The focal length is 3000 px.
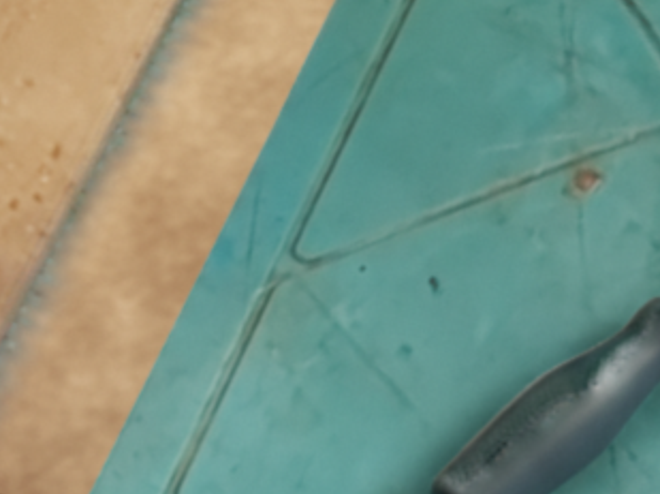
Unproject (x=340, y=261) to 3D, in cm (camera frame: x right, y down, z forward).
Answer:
(0.3, 0.4, 84.8)

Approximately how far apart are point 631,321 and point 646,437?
1.24 inches

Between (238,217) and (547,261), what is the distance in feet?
0.294

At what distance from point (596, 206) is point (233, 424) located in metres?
0.123

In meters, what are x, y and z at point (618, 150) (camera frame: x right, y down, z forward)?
(0.083, -0.028, 0.865)

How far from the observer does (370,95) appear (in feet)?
2.891

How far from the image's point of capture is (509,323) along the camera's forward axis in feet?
2.733

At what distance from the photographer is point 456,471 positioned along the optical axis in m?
0.783

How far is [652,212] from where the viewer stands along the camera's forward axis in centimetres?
85.1

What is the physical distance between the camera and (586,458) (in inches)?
31.21

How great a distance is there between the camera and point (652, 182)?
0.857 m

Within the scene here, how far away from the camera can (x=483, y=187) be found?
0.860 metres

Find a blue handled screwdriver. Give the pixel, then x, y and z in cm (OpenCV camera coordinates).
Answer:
(528, 448), at (5.2, 5.2, 78.3)

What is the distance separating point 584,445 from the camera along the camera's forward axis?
2.589ft

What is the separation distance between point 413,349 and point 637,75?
0.376 feet
